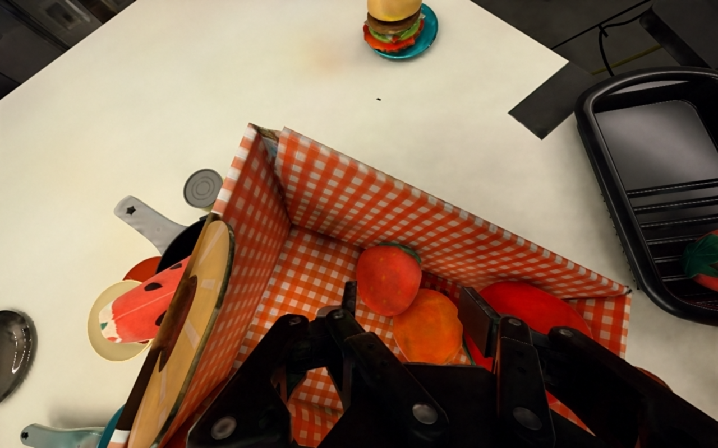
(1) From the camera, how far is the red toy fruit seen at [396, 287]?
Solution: about 6.8 in
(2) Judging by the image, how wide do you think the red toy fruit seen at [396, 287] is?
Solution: about 1.8 in
